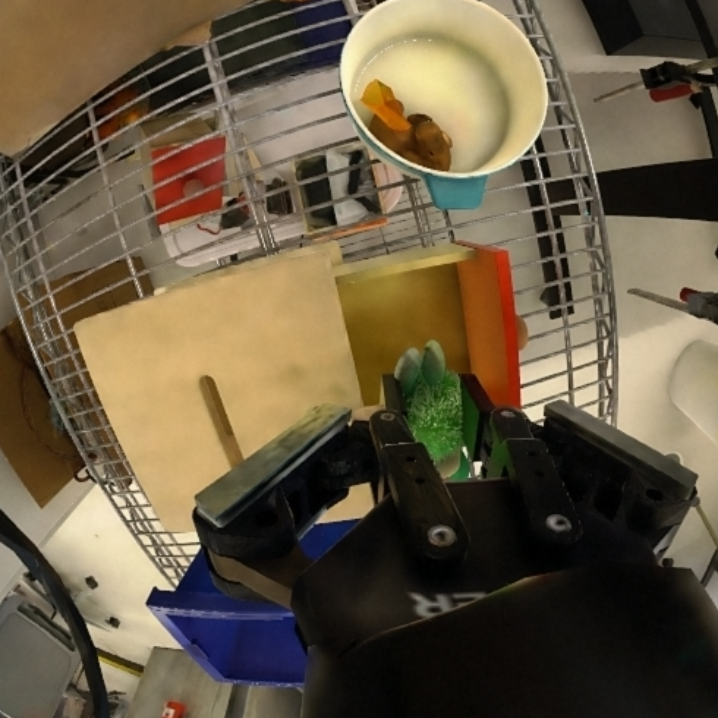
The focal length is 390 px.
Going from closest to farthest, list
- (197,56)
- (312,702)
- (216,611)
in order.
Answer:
(312,702) → (216,611) → (197,56)

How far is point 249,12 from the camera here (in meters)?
0.47

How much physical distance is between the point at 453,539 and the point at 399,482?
0.82 inches

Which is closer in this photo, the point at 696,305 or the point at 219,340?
the point at 219,340

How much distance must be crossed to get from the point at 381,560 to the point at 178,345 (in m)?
0.15

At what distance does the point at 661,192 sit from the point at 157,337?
25.01 inches

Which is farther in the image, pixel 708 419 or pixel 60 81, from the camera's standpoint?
pixel 708 419

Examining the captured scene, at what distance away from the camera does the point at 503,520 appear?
8.1 centimetres

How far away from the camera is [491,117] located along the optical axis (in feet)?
0.77

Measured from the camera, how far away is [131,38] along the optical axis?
0.606 ft

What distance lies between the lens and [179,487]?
0.21 m

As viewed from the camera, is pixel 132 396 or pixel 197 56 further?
pixel 197 56

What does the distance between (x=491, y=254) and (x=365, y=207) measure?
466 millimetres

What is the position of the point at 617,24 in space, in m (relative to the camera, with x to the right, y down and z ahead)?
(0.716, -0.893, 0.607)

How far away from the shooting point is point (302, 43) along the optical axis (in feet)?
1.66

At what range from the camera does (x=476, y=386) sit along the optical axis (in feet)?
0.50

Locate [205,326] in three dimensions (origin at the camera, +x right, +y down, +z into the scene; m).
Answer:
(-0.073, -0.016, 0.176)

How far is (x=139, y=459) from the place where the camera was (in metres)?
0.20

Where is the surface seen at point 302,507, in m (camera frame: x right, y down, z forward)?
(-0.016, 0.042, 0.105)

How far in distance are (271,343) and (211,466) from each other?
0.275 ft

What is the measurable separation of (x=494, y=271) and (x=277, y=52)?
2.007 ft

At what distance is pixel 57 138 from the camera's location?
2.169 ft

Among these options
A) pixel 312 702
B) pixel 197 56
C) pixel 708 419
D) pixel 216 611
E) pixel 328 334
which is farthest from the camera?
pixel 708 419
